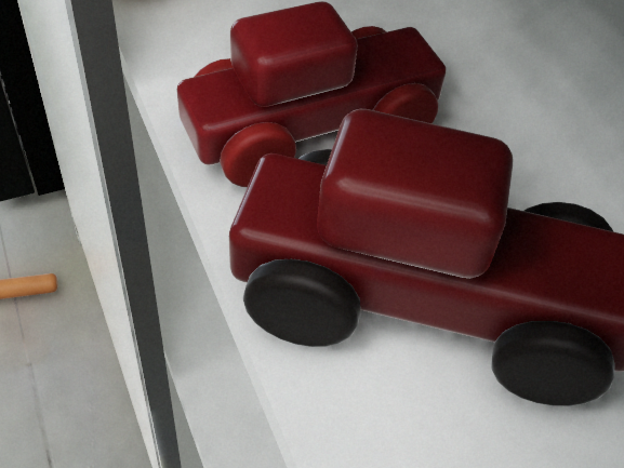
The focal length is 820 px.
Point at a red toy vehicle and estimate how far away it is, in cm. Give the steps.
Pixel: (588, 285)
Edges: (431, 327), (478, 134)
Size in pixels = sqrt((478 - 431)^2 + (327 - 134)^2) = 199 px
True size ≈ 7.9 cm
Depth = focal length * true size / size in pixels = 820 * 7.9 / 199 = 32.6 cm
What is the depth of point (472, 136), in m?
0.298
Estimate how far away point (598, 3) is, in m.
0.514
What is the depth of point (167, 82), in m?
0.425
